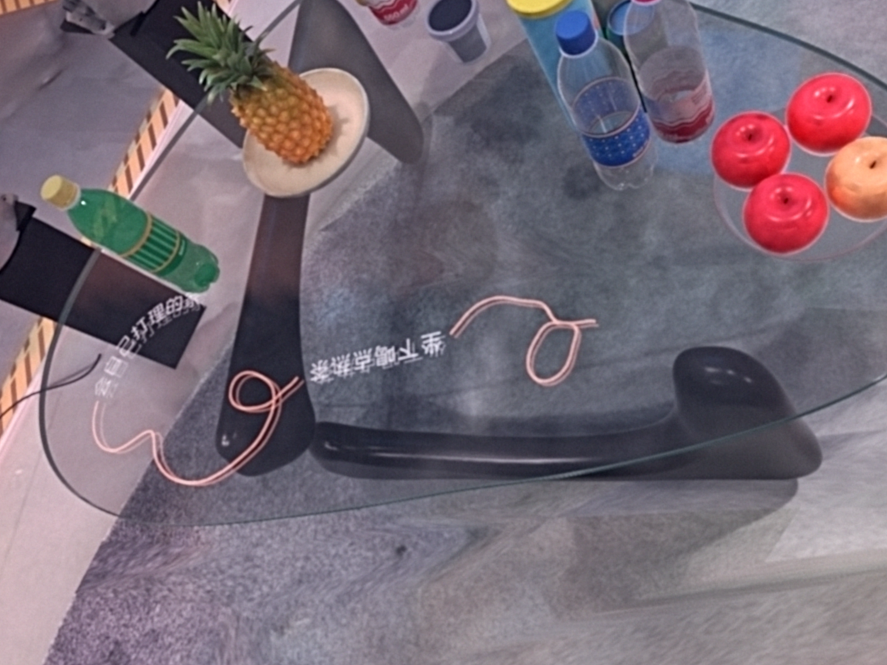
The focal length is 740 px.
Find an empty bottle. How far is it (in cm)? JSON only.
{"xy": [616, 135], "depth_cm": 68.1}
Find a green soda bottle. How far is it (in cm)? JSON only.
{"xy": [82, 206], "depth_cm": 79.6}
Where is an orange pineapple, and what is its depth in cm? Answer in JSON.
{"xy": [290, 129], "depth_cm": 91.2}
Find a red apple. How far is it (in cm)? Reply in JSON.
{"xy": [787, 201], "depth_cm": 63.9}
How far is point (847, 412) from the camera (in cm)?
97.9
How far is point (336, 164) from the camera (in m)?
0.953
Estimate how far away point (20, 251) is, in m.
1.166
